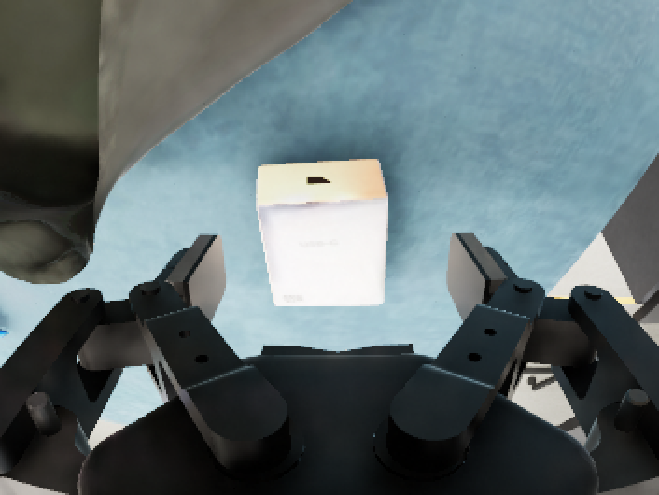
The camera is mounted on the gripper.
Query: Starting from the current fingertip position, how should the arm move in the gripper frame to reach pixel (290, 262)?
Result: 2.0 cm to the left; 2.1 cm down; 3.8 cm forward.
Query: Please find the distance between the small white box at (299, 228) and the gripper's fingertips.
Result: 3.2 cm.
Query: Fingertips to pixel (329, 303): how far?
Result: 7.4 cm.
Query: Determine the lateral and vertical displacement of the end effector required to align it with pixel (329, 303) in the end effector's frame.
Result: 0.3 cm to the left; 5.2 cm down.
